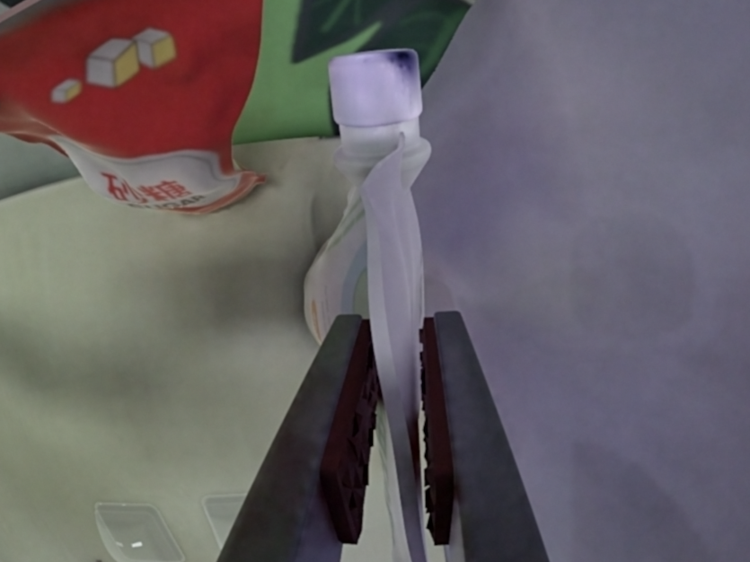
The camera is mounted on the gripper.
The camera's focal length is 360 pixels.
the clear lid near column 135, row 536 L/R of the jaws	Left
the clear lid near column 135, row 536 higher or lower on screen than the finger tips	Lower
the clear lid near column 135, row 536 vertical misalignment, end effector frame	Down by 0.212 m
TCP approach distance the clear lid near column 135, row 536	0.027 m
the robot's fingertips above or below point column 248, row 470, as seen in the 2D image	Above
